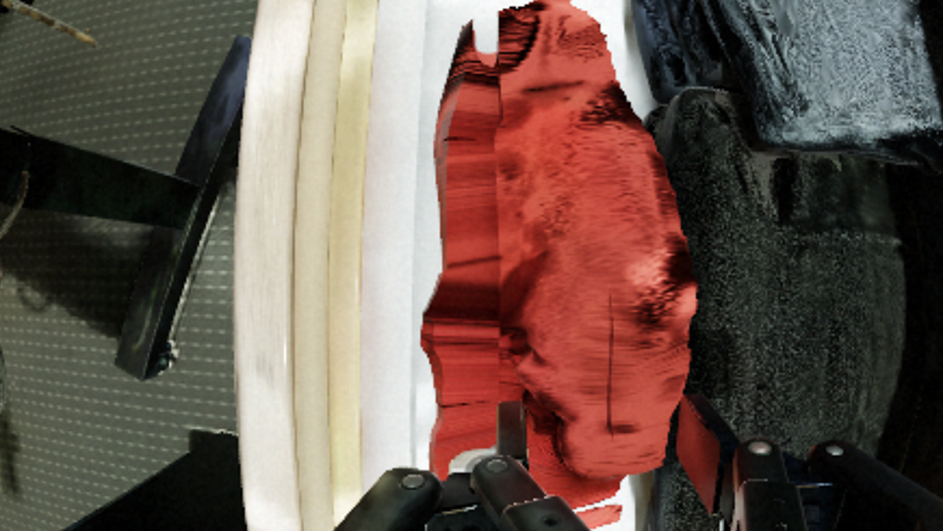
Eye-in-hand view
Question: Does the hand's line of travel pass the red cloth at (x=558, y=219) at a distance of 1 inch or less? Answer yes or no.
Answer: no

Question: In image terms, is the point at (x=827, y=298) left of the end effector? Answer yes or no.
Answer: no

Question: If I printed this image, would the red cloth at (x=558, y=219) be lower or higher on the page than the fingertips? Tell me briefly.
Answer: The red cloth at (x=558, y=219) is higher in the image.

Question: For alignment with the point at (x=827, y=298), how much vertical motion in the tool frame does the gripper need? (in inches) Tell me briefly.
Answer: Just 0.8 inches up.

